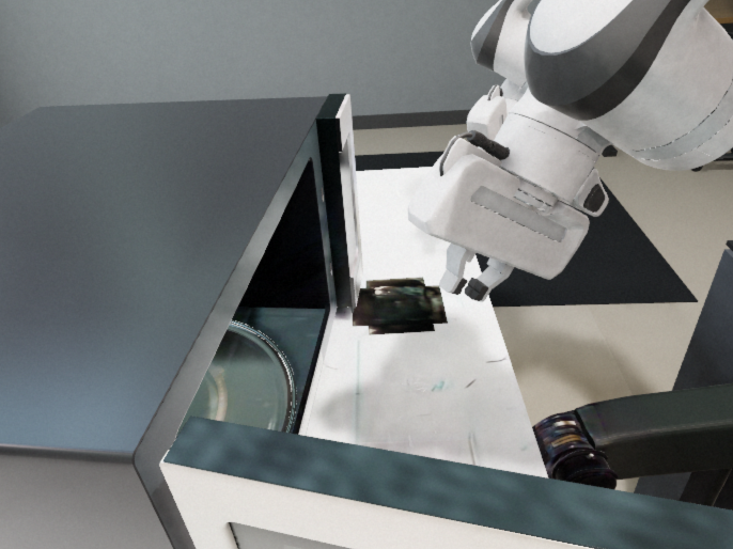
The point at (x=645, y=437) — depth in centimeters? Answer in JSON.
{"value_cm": 88.5}
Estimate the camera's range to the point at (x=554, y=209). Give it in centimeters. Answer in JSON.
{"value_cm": 49.6}
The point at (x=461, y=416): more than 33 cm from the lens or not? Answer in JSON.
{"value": true}
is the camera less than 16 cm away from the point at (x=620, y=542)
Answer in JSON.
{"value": false}
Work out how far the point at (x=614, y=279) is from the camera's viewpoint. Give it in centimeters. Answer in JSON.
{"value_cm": 214.4}
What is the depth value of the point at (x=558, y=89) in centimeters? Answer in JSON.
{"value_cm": 33.7}
